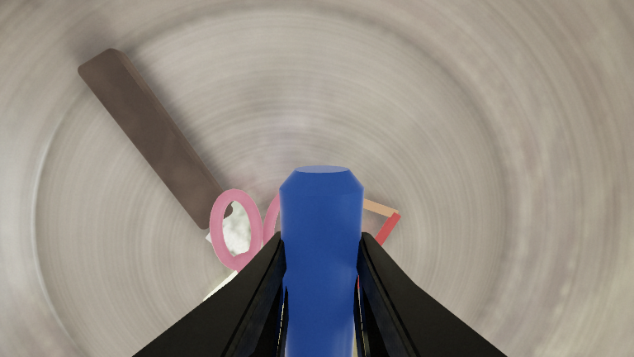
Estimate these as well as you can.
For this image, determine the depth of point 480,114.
18.7 cm.
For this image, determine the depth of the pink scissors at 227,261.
17.1 cm.
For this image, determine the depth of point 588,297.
17.2 cm.
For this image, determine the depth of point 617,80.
11.9 cm.
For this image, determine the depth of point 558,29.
12.2 cm.
